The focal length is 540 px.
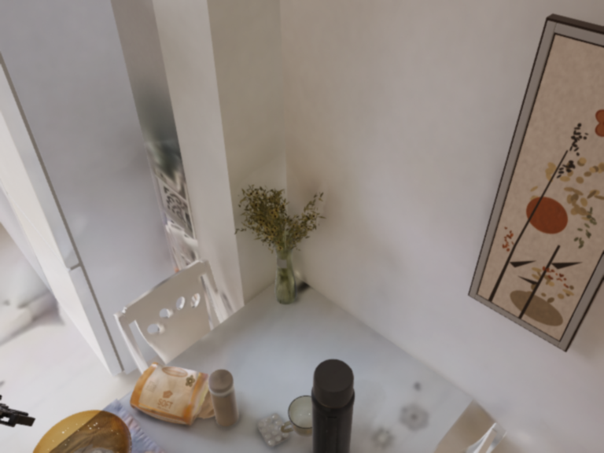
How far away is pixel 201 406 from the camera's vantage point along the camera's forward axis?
1657 millimetres

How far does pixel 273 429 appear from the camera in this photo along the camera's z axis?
1601mm

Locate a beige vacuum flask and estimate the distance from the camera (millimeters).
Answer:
(227,411), 1563 millimeters

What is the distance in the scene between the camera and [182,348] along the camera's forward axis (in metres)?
1.962

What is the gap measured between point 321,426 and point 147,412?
59.2 centimetres

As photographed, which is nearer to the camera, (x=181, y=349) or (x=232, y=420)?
(x=232, y=420)

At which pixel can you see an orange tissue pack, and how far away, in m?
(159, 402), 1.639 m

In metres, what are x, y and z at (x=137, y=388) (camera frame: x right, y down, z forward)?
(-0.501, 0.491, 1.655)

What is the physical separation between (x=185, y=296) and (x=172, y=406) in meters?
0.409

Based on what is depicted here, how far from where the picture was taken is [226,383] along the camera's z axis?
59.18 inches

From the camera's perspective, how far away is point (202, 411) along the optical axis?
164.6cm

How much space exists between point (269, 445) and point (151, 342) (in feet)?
1.868

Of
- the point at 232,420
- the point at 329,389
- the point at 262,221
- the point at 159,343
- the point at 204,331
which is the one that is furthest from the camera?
the point at 204,331

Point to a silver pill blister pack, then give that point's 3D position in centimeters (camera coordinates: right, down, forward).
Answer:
[267,429], at (-10.1, 59.8, 160.0)

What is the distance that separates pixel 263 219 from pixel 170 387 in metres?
0.583

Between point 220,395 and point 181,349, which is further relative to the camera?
point 181,349

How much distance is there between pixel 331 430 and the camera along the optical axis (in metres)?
1.345

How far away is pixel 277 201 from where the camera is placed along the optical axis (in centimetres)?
174.0

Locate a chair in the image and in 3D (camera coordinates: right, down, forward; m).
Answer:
(181, 330), at (-0.431, 0.372, 1.945)

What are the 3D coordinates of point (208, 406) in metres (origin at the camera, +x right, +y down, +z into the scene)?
(-0.288, 0.553, 1.666)

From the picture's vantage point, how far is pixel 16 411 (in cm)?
151.4
